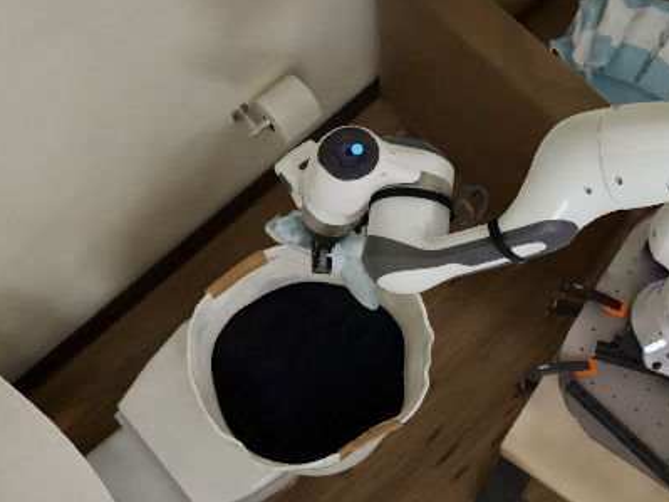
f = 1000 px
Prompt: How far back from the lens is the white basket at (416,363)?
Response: Maybe 5.8 ft.

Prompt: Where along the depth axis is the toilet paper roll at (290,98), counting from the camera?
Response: Depth: 7.1 ft.

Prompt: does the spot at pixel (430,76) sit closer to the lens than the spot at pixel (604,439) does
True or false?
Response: false

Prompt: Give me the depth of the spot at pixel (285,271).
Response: 6.1 ft or so.

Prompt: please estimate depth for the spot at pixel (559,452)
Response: Depth: 5.4 ft.

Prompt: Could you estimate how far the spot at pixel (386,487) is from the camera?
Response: Around 7.9 ft.

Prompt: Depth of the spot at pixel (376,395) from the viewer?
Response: The camera is 6.1 ft from the spot at pixel (376,395).

